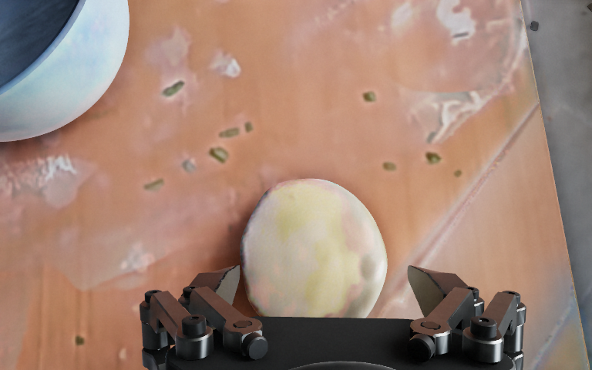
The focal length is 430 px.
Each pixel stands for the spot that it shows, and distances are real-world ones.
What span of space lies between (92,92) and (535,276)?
0.912 ft

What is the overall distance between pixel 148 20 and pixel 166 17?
0.50 inches

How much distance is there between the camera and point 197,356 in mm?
113

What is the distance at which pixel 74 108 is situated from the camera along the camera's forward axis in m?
0.24

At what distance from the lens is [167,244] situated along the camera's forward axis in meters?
0.26

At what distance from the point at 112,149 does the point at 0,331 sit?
125mm

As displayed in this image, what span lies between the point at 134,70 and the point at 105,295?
144mm

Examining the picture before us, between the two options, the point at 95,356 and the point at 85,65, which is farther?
the point at 95,356

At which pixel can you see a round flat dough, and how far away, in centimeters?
(302, 233), 23.6 centimeters

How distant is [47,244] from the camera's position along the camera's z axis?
0.26m

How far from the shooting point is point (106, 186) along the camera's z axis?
0.27 m

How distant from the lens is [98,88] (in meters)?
0.25

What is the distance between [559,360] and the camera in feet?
0.81

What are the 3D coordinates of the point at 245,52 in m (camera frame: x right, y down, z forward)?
(-0.033, -0.088, 0.285)

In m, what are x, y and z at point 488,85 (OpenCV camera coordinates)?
(0.123, -0.063, 0.277)

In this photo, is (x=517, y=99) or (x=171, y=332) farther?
(x=517, y=99)

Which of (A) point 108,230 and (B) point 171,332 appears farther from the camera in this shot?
(A) point 108,230

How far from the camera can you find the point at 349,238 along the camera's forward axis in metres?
0.24
